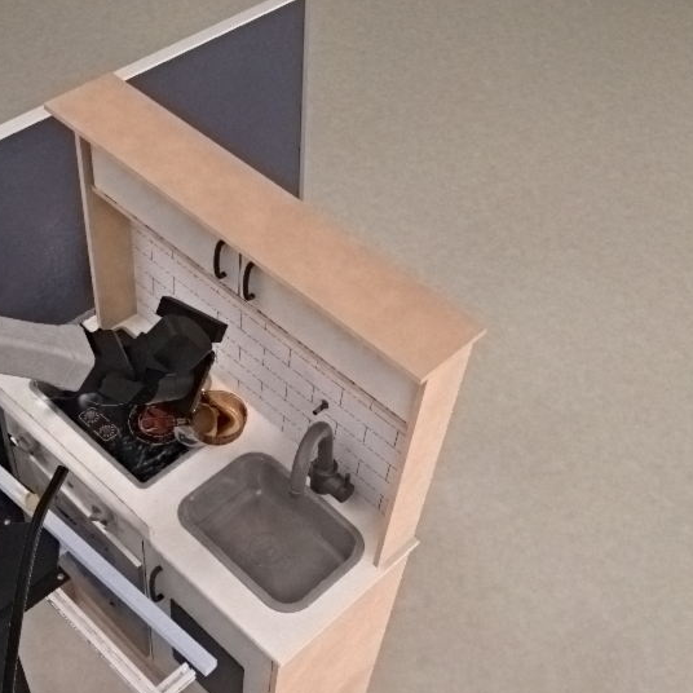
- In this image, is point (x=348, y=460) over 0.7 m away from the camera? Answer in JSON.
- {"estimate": true}
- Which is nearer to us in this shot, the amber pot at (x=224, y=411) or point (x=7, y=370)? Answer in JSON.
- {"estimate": "point (x=7, y=370)"}
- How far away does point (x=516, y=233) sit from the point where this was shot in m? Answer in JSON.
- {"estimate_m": 3.01}
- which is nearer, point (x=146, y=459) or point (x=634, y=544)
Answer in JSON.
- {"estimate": "point (x=146, y=459)"}
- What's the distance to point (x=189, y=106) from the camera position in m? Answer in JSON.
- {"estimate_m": 1.83}
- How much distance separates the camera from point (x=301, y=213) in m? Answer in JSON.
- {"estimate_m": 1.22}
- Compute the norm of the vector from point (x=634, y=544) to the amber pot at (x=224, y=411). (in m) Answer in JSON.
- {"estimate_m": 1.23}
